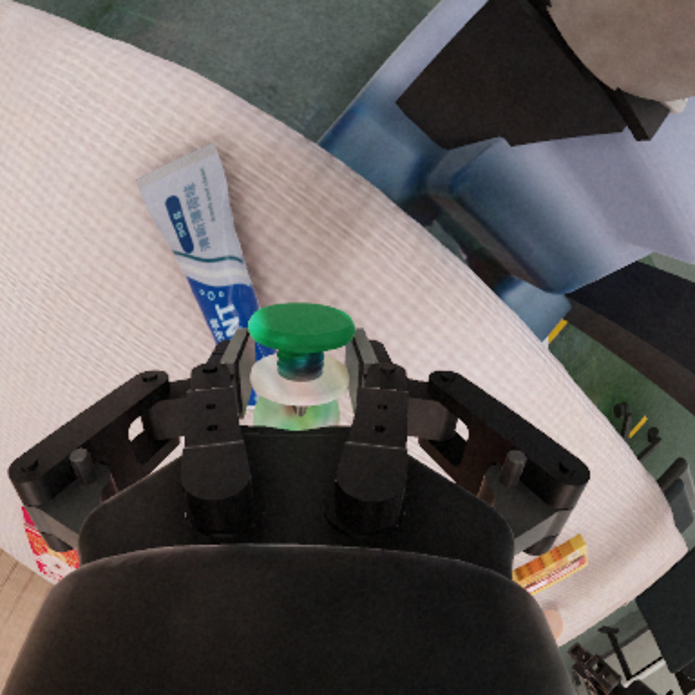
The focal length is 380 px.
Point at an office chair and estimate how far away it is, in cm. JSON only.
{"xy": [656, 590], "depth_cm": 80.4}
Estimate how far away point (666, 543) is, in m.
0.379
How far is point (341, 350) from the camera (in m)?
0.261
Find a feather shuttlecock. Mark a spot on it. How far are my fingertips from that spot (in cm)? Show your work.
Where the fingertips would meet: at (299, 355), depth ≈ 15.5 cm
Feather shuttlecock: at (310, 375), depth ≈ 14.2 cm
Forward = object depth − fingertip depth = 14.2 − 15.5 = -1.3 cm
Right of the fingertips ≈ 0.4 cm
Down from the fingertips ≈ 0.7 cm
Total distance = √(forward² + right² + down²) = √((-1.3)² + 0.4² + 0.7²) = 1.5 cm
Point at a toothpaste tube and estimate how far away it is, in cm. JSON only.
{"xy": [198, 207], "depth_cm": 20.4}
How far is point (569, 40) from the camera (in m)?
0.150
